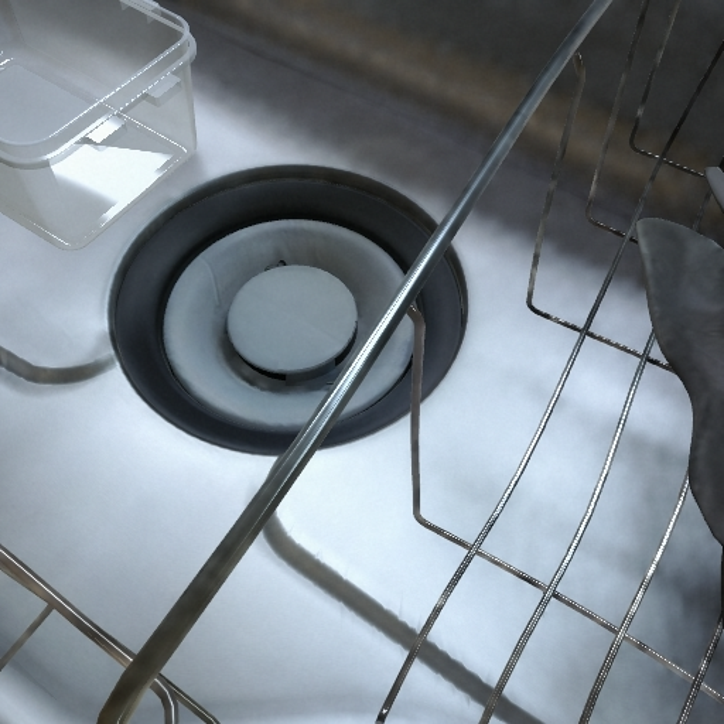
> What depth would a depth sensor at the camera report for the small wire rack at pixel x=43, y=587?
About 5.6 inches
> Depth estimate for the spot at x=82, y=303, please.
About 14.2 inches
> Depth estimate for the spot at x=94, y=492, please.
About 12.0 inches
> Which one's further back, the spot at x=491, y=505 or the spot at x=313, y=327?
The spot at x=313, y=327
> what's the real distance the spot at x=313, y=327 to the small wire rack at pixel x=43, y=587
About 9.9 inches
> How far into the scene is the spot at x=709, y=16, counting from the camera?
About 13.3 inches
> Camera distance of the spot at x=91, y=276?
About 14.6 inches
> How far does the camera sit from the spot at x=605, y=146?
About 10.8 inches
